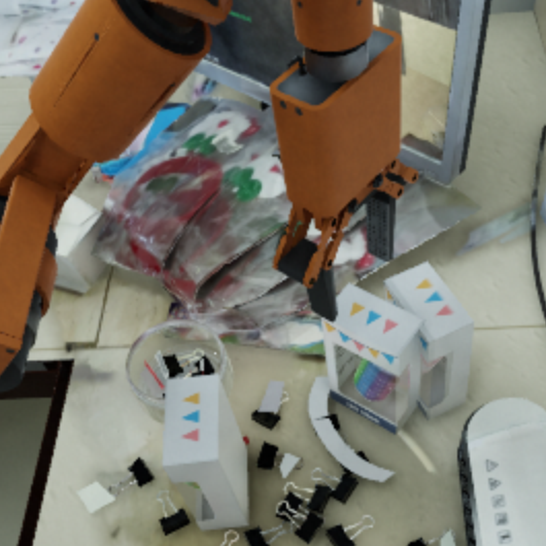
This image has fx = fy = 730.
the spot at (406, 174) camera distance (inches)	21.0
depth reading for the toy box located at (363, 324) (inches)	24.3
the spot at (248, 431) depth from viewpoint (inches)	28.4
